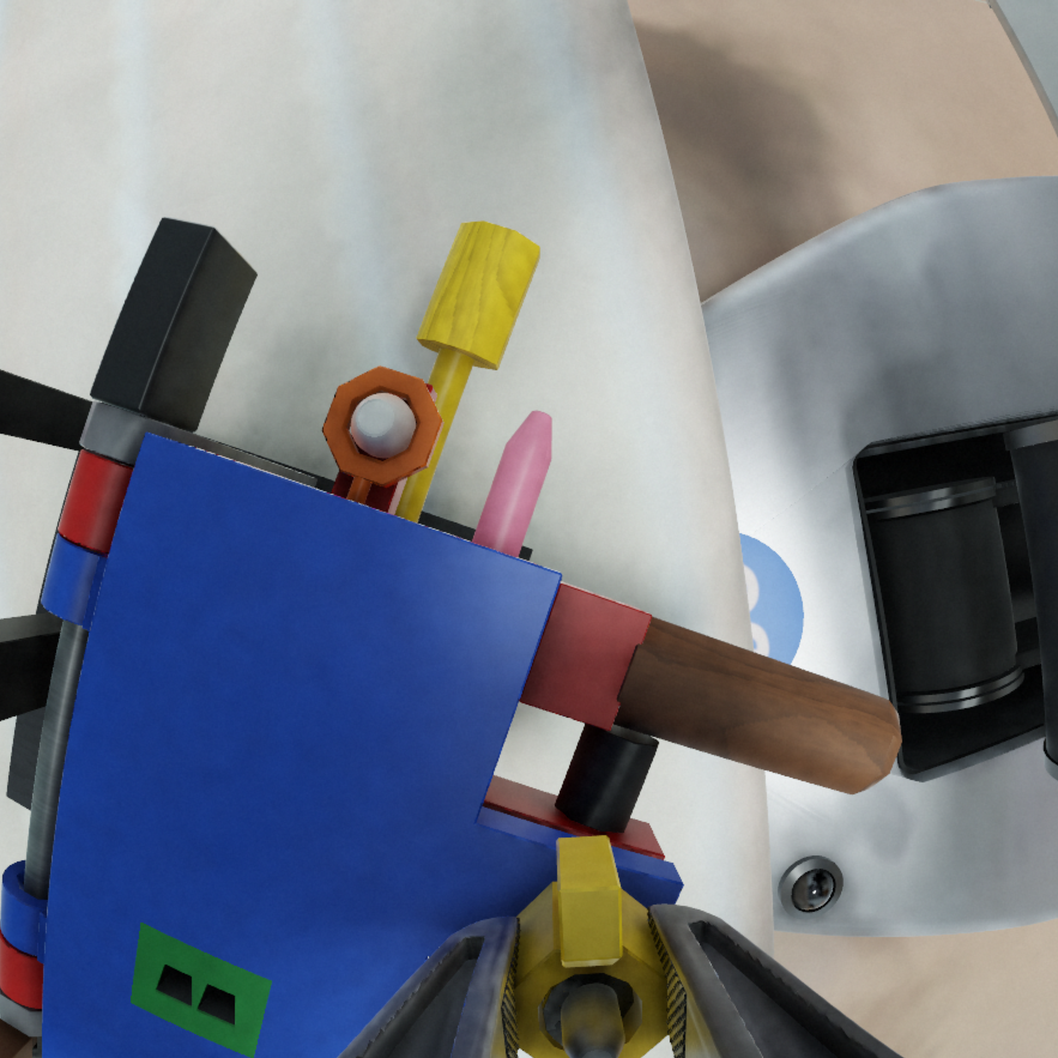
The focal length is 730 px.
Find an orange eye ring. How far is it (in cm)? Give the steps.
Position in the image: (362, 388)
Edges: (331, 454), (434, 403)
Span in the image = √((434 − 331)² + (454 − 403)²) = 115 px
Actual span ≈ 1.8 cm
Depth = focal length × actual span ÷ span in the image = 730 × 1.8 ÷ 115 = 11.4 cm
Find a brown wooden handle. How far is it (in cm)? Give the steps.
Position in the image: (599, 672)
Edges: (700, 751), (736, 646)
Span in the image = √((736 − 700)² + (751 − 646)²) = 111 px
Actual span ≈ 1.9 cm
Depth = focal length × actual span ÷ span in the image = 730 × 1.9 ÷ 111 = 12.5 cm
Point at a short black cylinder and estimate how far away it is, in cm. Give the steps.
Position in the image: (629, 755)
Edges: (570, 763), (640, 789)
Span in the image = √((640 − 570)² + (789 − 763)²) = 75 px
Actual span ≈ 1.3 cm
Depth = focal length × actual span ÷ span in the image = 730 × 1.3 ÷ 75 = 12.7 cm
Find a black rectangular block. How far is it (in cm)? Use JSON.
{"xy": [175, 295], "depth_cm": 10.0}
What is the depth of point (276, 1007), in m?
0.098
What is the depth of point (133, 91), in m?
0.207
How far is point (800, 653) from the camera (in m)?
0.395
